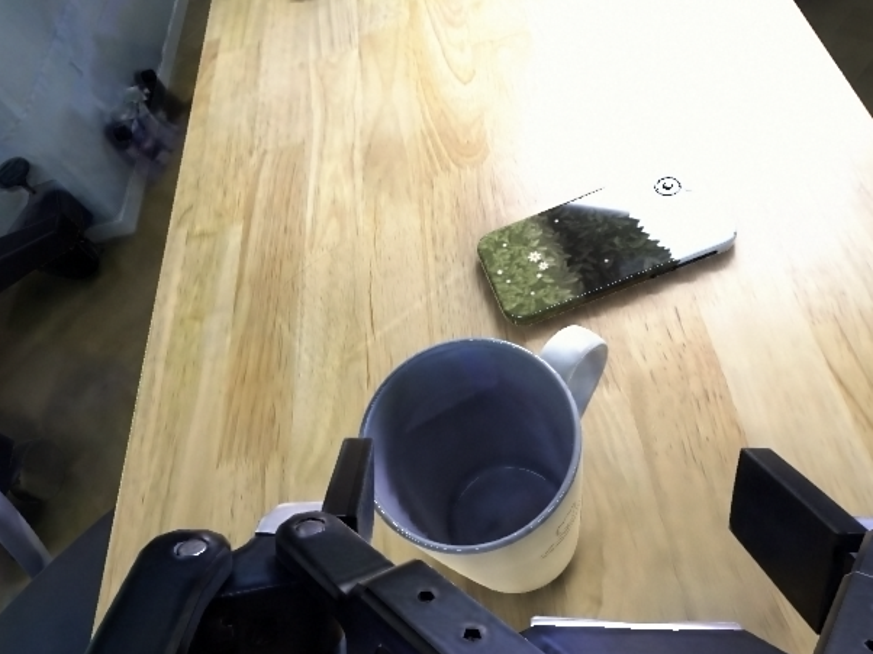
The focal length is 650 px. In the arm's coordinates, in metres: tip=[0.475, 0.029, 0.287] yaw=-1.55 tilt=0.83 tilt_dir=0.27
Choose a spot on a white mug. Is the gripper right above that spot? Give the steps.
White mug: pixel (503, 512)
Spot straight below the gripper: (583, 586)
Error right in the image ≈ -0.036 m
Error up in the image ≈ 0.035 m
Image right, in the arm's axes = (cos(yaw), sin(yaw)) = (cos(-1.55), sin(-1.55)) = (0.021, -1.000)
Image up, in the arm's axes = (-sin(yaw), cos(yaw)) = (1.000, 0.021)
Move = error right × image right + error up × image up = -0.036 × (0.021, -1.000) + 0.035 × (1.000, 0.021) = (0.034, 0.037) m
Goal = tip + move = (0.475, 0.029) + (0.034, 0.037) = (0.509, 0.066) m
Distance to move = √(0.034² + 0.037²) = 0.050 m
Lined up (within 0.02 m)? 0.050 ≥ 0.02, so no
